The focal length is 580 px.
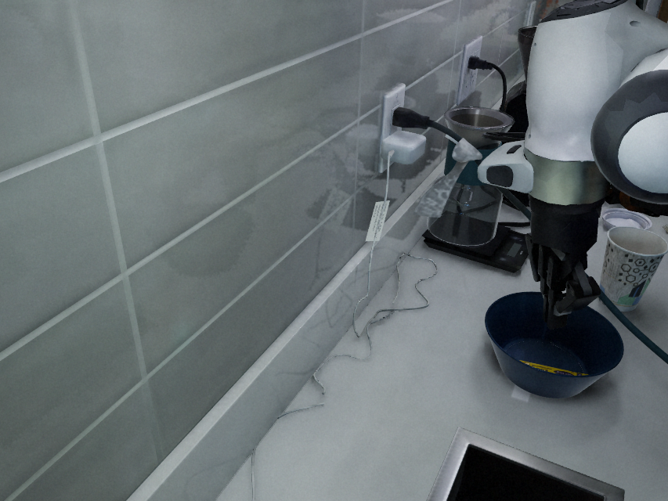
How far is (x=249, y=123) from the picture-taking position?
516mm

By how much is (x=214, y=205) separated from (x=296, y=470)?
1.060 ft

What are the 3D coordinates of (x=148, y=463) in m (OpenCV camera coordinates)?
(-0.162, 0.186, 0.512)

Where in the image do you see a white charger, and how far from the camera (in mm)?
(409, 142), 807 mm

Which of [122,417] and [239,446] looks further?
[239,446]

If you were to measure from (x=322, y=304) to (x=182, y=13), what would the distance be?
0.418 m

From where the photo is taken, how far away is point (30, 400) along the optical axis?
14.79 inches

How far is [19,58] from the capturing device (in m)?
0.310

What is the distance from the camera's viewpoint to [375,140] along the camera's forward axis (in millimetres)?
801

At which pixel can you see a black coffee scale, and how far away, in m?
(498,250), 1.035 m

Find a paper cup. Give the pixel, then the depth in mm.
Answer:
[631,273], 867 mm

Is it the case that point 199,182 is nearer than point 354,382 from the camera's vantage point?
Yes

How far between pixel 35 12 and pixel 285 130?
286mm

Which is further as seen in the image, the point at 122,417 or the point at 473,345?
the point at 473,345

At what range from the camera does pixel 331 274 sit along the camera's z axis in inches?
30.82

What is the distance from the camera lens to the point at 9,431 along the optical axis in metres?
0.368

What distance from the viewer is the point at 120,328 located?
1.427ft

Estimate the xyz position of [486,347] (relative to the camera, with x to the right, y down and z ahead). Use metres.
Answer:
(0.219, 0.139, 0.832)

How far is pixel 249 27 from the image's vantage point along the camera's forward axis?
0.480 meters

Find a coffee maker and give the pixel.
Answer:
[482, 117]

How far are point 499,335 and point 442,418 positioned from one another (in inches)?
6.49
